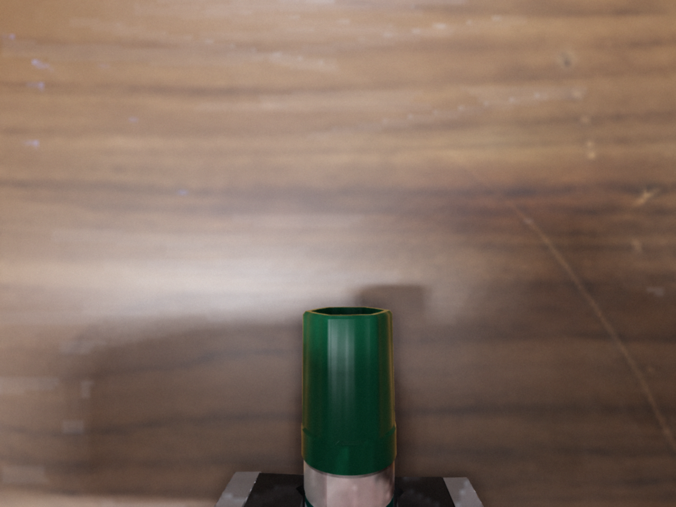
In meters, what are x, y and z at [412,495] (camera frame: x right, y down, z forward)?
(0.013, 0.043, 0.069)

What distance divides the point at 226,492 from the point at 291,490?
0.012 meters

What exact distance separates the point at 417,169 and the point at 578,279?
46mm

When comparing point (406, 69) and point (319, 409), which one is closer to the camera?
point (319, 409)

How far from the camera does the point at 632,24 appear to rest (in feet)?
0.311

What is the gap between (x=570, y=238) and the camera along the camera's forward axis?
93 mm

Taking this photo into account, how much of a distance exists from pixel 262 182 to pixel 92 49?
57mm

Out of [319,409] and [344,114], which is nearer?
[319,409]

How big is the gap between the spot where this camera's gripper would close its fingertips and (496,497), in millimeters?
37

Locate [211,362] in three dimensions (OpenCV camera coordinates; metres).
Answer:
(-0.031, 0.027, 0.096)

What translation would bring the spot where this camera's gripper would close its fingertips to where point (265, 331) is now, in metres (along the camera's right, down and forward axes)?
(-0.020, -0.033, 0.016)

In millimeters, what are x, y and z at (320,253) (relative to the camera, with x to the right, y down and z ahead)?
(-4, 0, 96)

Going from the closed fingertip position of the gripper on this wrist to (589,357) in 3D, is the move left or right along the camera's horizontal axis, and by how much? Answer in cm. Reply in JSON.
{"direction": "right", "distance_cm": 5.7}

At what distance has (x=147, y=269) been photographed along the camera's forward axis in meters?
0.098

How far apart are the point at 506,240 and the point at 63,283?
0.110 m

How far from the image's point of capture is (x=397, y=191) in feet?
0.314

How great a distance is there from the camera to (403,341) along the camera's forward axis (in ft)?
0.309

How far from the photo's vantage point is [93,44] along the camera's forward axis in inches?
3.97

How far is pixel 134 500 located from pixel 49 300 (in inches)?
2.12

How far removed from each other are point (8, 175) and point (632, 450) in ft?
0.548

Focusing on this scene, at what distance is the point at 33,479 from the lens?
9.7cm

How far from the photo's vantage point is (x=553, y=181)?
94 millimetres

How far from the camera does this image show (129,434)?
96mm

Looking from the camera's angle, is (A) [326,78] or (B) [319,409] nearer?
(B) [319,409]
